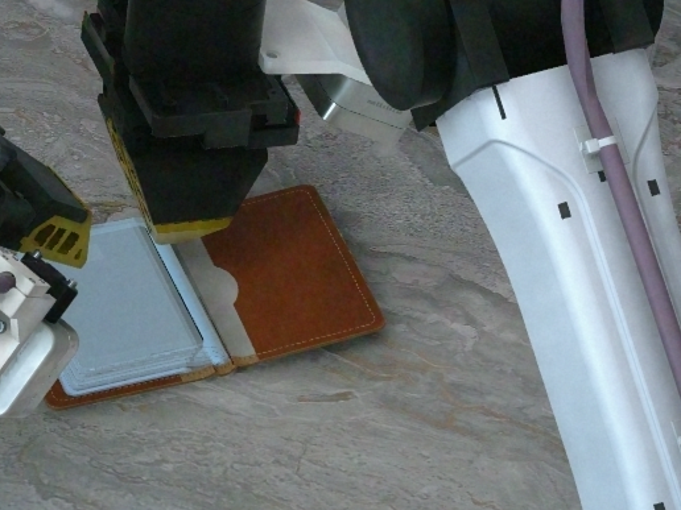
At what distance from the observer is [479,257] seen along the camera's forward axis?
1.505 m

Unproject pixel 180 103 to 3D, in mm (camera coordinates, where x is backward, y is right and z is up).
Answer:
(-1398, -66, 62)

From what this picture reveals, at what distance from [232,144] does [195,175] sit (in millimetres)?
38

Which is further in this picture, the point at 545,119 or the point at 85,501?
the point at 85,501

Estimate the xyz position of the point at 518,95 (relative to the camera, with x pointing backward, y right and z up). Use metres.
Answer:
(-1.106, 0.057, 0.052)

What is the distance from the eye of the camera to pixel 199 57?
4.588 feet

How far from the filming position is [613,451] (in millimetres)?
1102

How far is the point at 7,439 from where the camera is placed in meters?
1.406

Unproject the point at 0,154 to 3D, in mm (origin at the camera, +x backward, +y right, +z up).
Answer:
(-1299, -129, 38)

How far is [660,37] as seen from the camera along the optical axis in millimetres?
1640

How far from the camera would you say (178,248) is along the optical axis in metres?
1.497

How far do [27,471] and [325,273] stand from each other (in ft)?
0.558

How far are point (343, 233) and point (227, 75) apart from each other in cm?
13.5

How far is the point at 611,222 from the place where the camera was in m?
1.107

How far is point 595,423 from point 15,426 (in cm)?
37.5

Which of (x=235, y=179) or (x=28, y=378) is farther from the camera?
(x=235, y=179)

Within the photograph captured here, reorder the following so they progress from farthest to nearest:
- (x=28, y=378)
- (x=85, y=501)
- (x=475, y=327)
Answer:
1. (x=475, y=327)
2. (x=85, y=501)
3. (x=28, y=378)

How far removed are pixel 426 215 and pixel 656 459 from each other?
44.3 cm

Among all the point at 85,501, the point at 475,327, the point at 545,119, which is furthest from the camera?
the point at 475,327

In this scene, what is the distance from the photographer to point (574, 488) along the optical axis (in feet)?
4.553

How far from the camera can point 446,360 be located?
4.756 ft

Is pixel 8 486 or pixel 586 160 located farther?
pixel 8 486

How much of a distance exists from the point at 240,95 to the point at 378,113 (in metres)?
0.067
